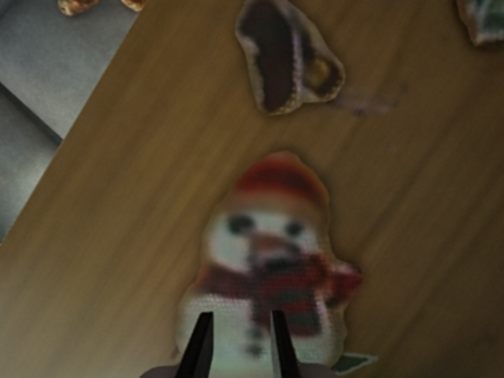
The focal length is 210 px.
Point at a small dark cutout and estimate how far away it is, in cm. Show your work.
Location: (279, 54)
Opposite edges: (247, 62), (323, 39)
Size in the image = √((323 - 247)² + (62 - 39)²) = 79 px
Actual size ≈ 4.6 cm
Depth = focal length × actual size / size in the image = 210 × 4.6 / 79 = 12.2 cm
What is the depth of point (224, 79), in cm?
12.4
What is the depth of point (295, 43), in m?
0.120
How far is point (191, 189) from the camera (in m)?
0.126
